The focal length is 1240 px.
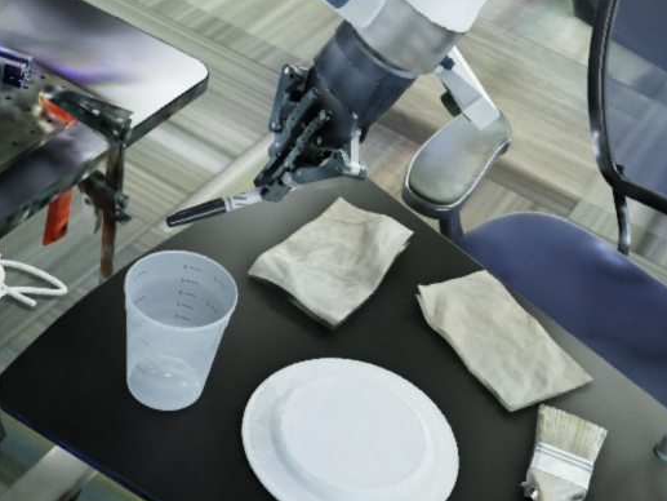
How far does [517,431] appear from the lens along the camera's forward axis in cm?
113.2

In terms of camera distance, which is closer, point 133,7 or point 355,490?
point 355,490

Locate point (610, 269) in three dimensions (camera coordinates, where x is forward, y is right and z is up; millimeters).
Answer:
(1678, 374, -25)

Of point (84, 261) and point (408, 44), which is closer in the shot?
point (408, 44)

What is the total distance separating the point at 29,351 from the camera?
3.553 feet

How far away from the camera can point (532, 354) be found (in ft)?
3.949

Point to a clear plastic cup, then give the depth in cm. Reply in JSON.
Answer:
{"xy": [177, 364], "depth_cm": 101.7}

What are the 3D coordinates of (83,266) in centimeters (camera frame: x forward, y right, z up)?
(217.7, -43.9, -2.8)

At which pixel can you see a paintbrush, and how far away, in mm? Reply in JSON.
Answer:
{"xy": [568, 434], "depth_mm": 1120}

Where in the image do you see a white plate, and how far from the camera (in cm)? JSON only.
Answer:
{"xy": [341, 417], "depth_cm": 108.1}

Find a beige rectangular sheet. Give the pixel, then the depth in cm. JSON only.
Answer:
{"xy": [343, 280], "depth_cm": 123.0}

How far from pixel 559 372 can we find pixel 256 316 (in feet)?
0.968

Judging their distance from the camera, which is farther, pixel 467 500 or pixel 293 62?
pixel 293 62

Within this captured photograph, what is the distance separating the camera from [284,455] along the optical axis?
3.420ft

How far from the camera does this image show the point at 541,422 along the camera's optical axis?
112.8cm

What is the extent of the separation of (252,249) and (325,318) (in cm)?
12.0

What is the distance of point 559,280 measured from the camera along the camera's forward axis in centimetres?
164.1

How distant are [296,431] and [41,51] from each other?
507mm

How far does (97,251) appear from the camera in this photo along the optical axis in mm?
2213

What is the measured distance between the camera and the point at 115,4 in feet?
9.302

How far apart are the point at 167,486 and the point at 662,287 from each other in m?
0.885
